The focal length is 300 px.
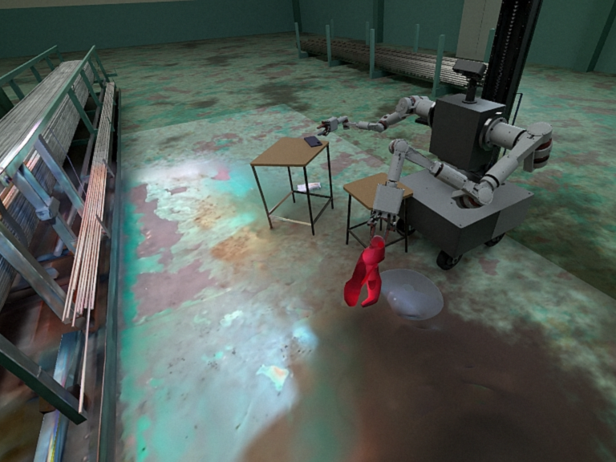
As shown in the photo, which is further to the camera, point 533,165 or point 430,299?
point 430,299

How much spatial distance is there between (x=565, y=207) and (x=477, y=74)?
1487 millimetres

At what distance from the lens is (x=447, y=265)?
1649 millimetres

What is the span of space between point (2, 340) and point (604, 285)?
251.2 centimetres

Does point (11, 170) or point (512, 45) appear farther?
point (11, 170)

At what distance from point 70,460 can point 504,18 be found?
2418mm

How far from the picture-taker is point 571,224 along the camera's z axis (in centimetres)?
180.8

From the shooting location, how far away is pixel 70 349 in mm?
1478

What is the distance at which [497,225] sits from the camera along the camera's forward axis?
1.479 m

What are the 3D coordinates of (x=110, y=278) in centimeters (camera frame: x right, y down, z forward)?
(-104.1, 25.9, 182.5)

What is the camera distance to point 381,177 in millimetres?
1725

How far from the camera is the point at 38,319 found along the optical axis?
1.768 meters

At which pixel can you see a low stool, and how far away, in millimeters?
(368, 188), 1641 millimeters

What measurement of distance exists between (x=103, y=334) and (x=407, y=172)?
7.798 feet

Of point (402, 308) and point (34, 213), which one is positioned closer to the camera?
point (402, 308)

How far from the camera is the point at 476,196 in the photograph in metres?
0.957

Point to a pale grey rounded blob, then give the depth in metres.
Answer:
[407,285], 1.465 metres

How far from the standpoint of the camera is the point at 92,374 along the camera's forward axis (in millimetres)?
1458

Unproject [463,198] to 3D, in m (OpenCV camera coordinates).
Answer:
(0.573, -0.118, 1.027)
